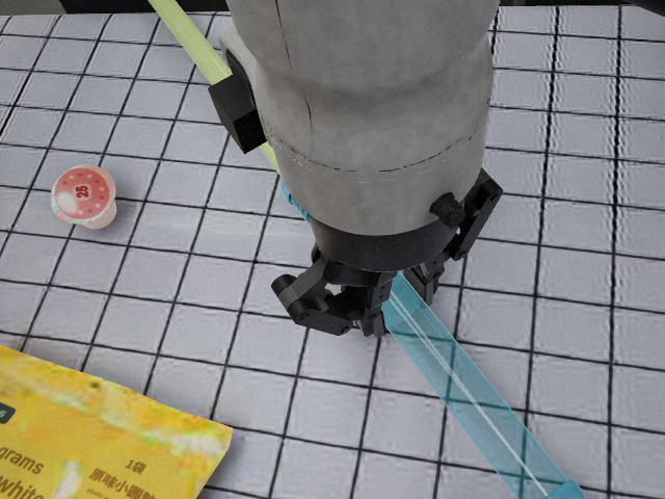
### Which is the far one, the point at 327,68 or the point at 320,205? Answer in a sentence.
The point at 320,205 lies farther out.

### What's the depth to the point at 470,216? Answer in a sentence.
I'd estimate 39.8 cm.

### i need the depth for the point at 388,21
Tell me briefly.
19.1 cm from the camera.

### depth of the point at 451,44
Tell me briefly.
Approximately 20.8 cm.

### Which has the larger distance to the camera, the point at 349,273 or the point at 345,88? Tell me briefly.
The point at 349,273, by depth.

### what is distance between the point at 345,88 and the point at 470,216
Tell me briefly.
Straight line: 20.0 cm.

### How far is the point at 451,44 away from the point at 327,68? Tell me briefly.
Close to 3.6 cm.

